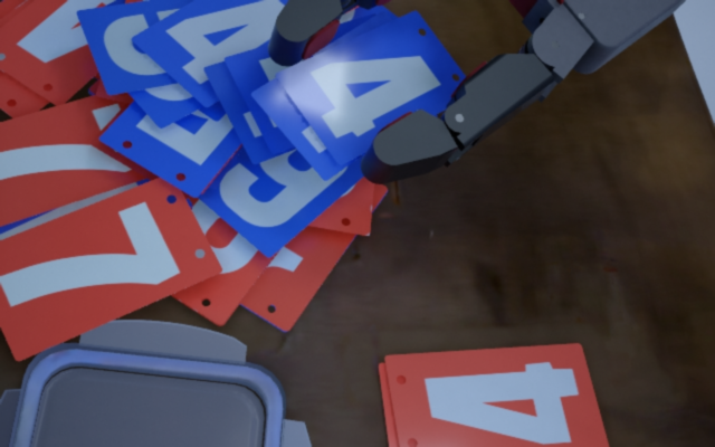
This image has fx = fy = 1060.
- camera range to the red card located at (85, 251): 68 centimeters
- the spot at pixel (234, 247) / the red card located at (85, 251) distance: 10 centimeters
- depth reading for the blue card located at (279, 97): 72 centimeters
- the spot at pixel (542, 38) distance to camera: 74 centimeters
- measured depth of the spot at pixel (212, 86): 74 centimeters
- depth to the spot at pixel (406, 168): 71 centimeters
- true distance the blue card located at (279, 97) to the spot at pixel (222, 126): 5 centimeters
